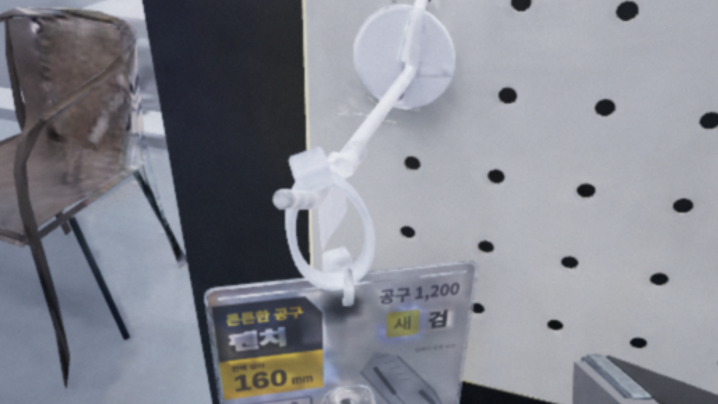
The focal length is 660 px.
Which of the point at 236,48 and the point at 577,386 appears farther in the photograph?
the point at 236,48

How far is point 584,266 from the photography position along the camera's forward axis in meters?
0.23

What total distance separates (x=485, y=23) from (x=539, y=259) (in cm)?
8.6

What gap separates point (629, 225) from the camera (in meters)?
0.22

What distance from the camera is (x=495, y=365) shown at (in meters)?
0.27

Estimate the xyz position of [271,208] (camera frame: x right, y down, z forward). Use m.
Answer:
(-0.047, 0.004, 0.352)

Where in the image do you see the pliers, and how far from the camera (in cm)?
[375, 338], 18.1 cm

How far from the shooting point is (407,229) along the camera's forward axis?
334 mm

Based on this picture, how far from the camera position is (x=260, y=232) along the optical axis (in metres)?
0.36

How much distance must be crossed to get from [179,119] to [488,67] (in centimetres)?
18.2

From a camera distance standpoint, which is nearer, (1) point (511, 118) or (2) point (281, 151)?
(1) point (511, 118)

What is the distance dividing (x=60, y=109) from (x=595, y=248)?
1.35 metres

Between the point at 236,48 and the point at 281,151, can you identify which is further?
the point at 281,151

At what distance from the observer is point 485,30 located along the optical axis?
20.3 centimetres

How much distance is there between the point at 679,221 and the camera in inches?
8.42

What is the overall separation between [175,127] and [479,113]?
18.0cm

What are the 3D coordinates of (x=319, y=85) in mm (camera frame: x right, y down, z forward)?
(-14, -40, 229)

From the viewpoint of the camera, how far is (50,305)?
147.2 cm
